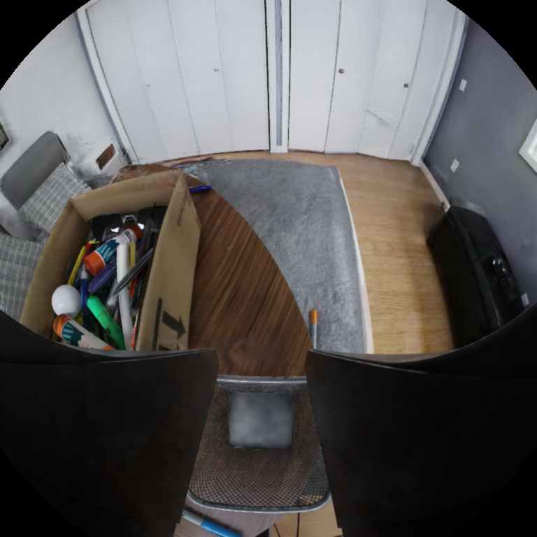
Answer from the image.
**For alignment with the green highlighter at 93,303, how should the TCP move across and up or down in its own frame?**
To line the gripper up with the green highlighter at 93,303 in its own frame, it should move 0.202 m left and 0.049 m down.

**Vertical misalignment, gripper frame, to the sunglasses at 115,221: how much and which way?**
Should be 0.029 m up.

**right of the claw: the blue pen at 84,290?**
No.

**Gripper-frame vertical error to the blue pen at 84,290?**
The up/down offset of the blue pen at 84,290 from the tool axis, in the end effector's frame, is 0.038 m down.

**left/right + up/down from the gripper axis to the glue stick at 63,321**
To line the gripper up with the glue stick at 63,321 in its own frame, it should move 0.221 m left and 0.050 m down.

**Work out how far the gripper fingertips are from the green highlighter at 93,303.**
Roughly 0.231 m.

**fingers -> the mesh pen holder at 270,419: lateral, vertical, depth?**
The mesh pen holder at 270,419 is 0.005 m right, 0.155 m down and 0.047 m forward.

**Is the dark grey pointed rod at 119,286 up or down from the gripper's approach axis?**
For pointing at the dark grey pointed rod at 119,286, the required vertical shift in gripper coordinates is down.

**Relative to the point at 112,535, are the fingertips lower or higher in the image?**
The fingertips are higher in the image.

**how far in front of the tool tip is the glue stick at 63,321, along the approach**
Still 0.060 m.

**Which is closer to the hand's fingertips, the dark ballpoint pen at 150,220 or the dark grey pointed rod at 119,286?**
The dark grey pointed rod is closer.

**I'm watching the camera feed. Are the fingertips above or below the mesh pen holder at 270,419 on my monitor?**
The fingertips appear above the mesh pen holder at 270,419 in the frame.

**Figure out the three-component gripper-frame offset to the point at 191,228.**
0.097 m left, 0.006 m up and 0.204 m forward in the hand's frame.

